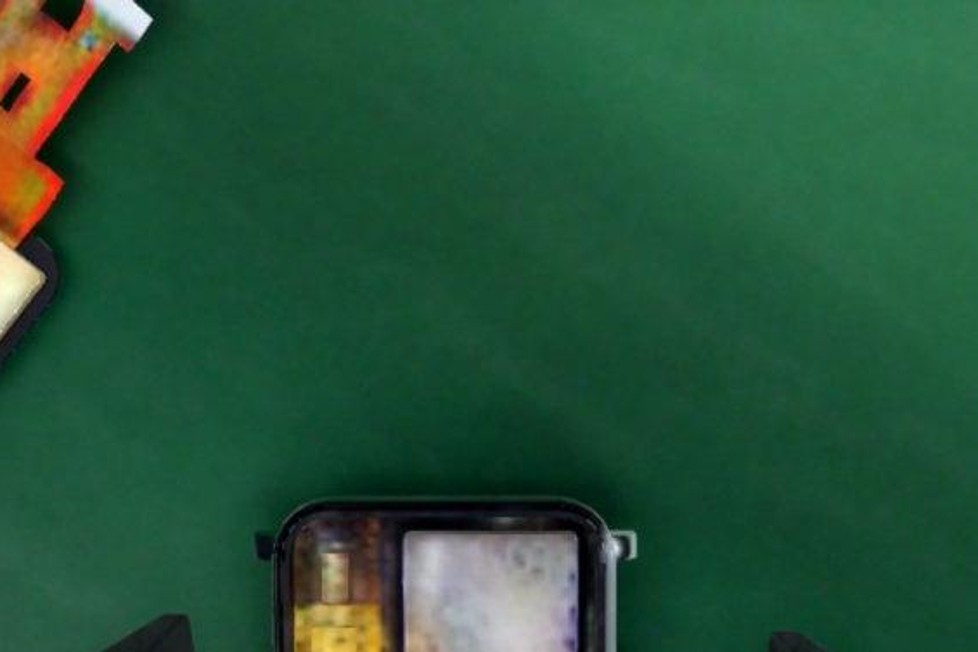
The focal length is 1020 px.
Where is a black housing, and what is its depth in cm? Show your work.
Location: (369, 606)
Opposite edges: (273, 644), (615, 644)
Size in pixels = 615 - 273 = 342 px
Physical size ≈ 4.5 cm
Distance = focal length * physical size / size in pixels = 1020 * 4.5 / 342 = 13.4 cm
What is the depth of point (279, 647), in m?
0.135
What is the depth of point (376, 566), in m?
0.139
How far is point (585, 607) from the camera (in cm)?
13.9
